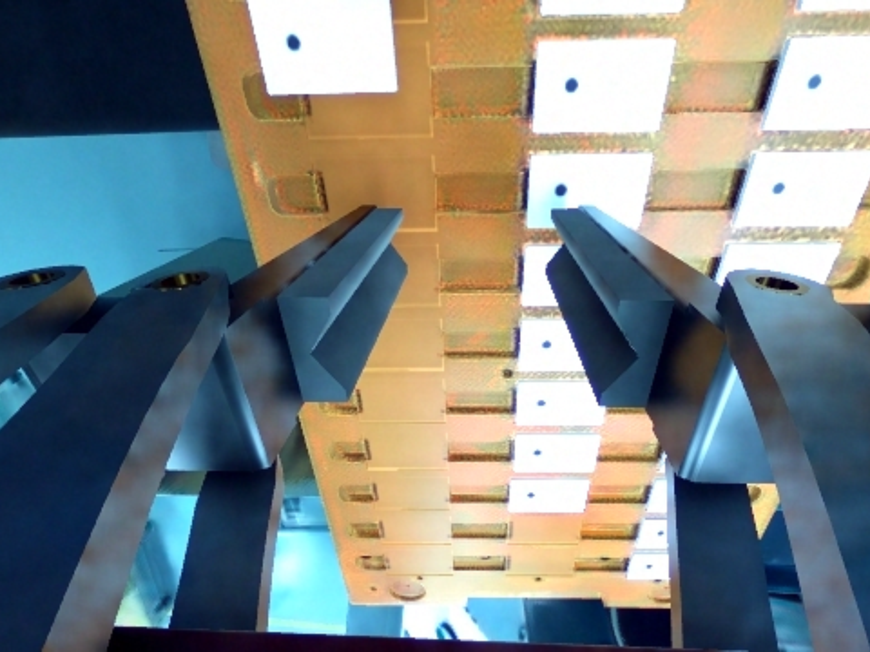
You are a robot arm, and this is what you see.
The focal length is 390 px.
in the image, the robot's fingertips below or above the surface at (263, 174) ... below
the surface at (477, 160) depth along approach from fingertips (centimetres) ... 1
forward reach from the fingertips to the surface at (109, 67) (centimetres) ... 29
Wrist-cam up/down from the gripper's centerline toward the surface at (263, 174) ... up
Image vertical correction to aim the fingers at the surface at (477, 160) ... up
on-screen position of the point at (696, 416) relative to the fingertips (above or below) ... below
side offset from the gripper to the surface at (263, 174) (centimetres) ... left: 6
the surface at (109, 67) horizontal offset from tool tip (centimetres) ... left: 33
